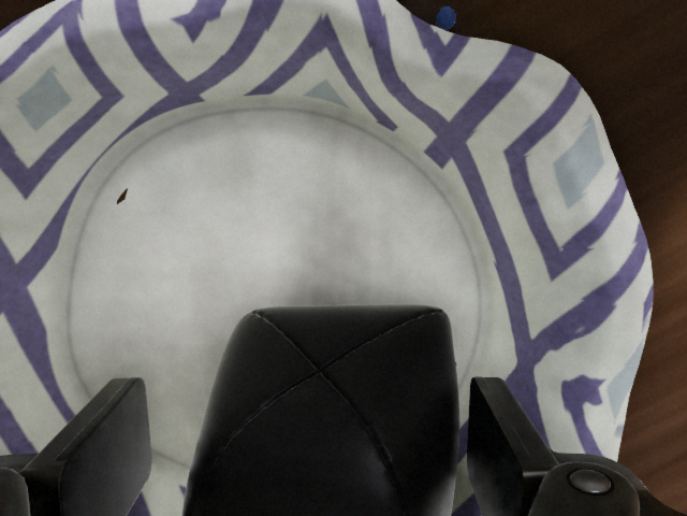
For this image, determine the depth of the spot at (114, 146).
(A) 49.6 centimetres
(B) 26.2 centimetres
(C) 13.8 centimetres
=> (C) 13.8 centimetres
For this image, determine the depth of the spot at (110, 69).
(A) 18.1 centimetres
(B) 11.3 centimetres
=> (B) 11.3 centimetres
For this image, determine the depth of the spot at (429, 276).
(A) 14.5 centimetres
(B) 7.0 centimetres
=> (A) 14.5 centimetres
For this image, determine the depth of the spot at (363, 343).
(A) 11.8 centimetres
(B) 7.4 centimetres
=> (A) 11.8 centimetres
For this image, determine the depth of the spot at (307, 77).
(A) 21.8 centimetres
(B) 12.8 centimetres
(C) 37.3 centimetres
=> (B) 12.8 centimetres
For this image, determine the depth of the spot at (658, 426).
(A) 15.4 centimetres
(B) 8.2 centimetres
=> (A) 15.4 centimetres
